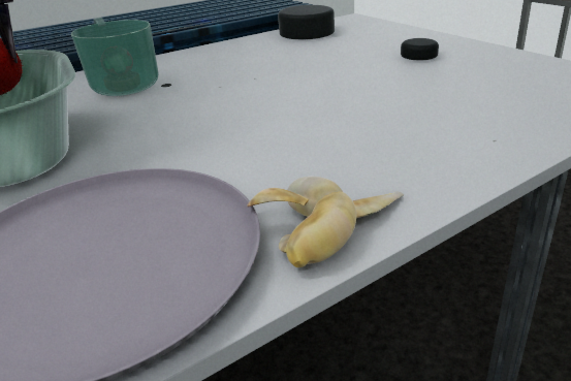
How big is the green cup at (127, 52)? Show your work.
Actual span ≈ 11.2 cm
Edges: (80, 61), (154, 48)
Span in pixels = √((154 − 80)² + (61 − 48)²) = 75 px
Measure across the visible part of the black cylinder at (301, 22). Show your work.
Actual span ≈ 12.0 cm
Edges: (279, 22), (334, 22)
Span in pixels = 334 − 279 = 55 px
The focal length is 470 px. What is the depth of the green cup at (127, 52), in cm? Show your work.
Distance = focal length × actual span ÷ span in pixels = 470 × 11.2 ÷ 75 = 70.2 cm
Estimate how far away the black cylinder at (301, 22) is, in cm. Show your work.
Distance = focal length × actual span ÷ span in pixels = 470 × 12.0 ÷ 55 = 102.5 cm
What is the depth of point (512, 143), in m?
0.556
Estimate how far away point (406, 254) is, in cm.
40.6
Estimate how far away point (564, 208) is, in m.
1.688
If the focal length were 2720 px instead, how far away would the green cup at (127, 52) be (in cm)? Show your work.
Distance = focal length × actual span ÷ span in pixels = 2720 × 11.2 ÷ 75 = 406.2 cm
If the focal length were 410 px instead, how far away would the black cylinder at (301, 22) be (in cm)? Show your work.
Distance = focal length × actual span ÷ span in pixels = 410 × 12.0 ÷ 55 = 89.5 cm
